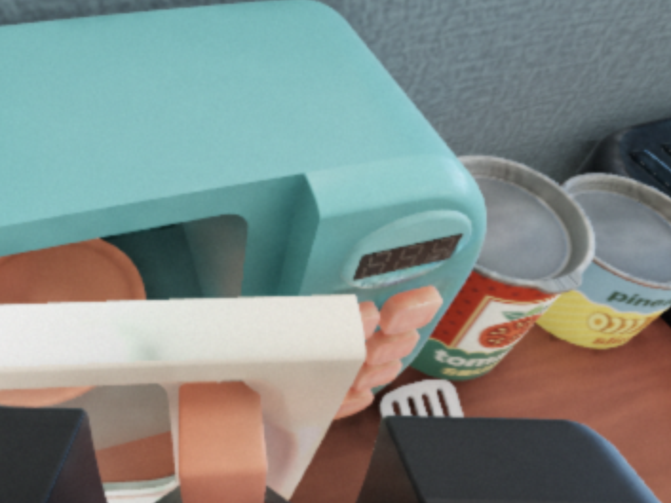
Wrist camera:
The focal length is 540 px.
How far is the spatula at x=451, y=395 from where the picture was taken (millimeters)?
Approximately 257 mm.
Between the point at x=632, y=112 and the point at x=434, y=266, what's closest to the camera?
Pretty sure it's the point at x=434, y=266.
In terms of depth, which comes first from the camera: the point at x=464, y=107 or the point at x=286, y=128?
The point at x=286, y=128 is nearer the lens.
